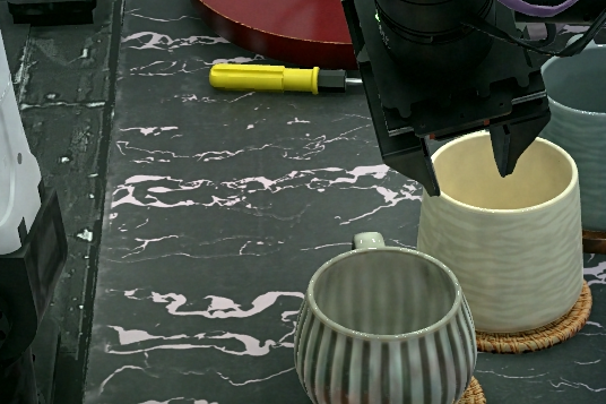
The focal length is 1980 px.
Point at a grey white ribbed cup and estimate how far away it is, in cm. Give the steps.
Pixel: (415, 314)
Edge pixels: (297, 317), (472, 317)
Size in the image = 472 - 297 = 175 px
Actual size ≈ 9.7 cm
Depth = focal length × actual size / size in the image = 1980 × 9.7 / 175 = 109.7 cm
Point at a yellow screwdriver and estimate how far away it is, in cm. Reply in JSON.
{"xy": [239, 79], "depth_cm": 144.9}
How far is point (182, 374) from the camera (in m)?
1.185
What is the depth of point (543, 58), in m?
1.481
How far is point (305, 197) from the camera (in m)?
1.338
